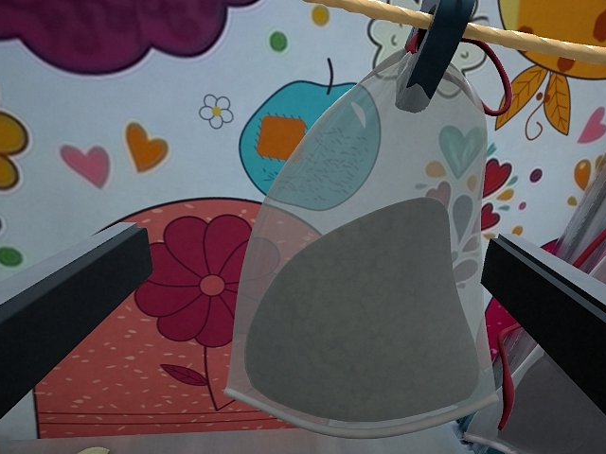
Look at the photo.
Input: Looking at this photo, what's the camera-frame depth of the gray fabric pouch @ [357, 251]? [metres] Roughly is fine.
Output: 0.11 m
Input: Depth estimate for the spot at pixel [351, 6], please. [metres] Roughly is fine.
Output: 0.09 m
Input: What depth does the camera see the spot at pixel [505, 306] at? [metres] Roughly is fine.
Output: 0.07 m
